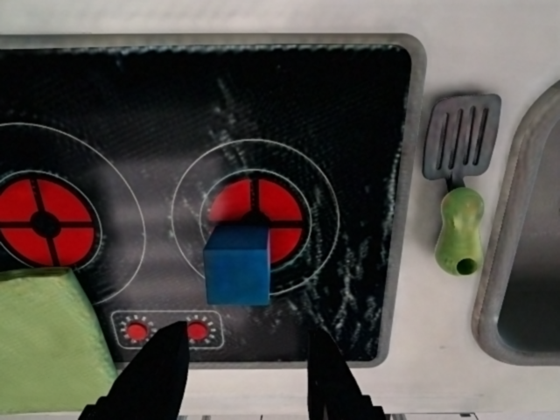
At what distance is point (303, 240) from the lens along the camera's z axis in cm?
17.2

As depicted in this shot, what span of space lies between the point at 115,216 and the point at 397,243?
0.509 ft

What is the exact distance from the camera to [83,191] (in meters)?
0.163

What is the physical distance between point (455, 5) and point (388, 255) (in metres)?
0.124

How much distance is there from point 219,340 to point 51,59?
0.173 metres

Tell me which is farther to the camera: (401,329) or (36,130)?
(401,329)

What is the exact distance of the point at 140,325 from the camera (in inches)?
7.45

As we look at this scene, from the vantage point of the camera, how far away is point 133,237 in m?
0.171

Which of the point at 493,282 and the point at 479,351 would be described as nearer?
the point at 493,282

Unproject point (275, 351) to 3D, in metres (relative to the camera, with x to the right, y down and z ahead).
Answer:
(-0.003, 0.090, 0.198)

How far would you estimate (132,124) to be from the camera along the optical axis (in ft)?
0.496

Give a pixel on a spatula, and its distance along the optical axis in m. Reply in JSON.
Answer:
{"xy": [460, 248], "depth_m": 0.155}

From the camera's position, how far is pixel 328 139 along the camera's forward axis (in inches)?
6.04

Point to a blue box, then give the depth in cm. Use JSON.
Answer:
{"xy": [234, 248], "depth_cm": 14.1}

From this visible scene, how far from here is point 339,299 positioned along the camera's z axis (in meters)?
0.185

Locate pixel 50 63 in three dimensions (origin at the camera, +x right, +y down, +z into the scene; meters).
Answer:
(-0.105, -0.067, 0.142)

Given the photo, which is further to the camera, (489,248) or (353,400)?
(489,248)

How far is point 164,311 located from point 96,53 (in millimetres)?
142

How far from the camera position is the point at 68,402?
0.667 ft
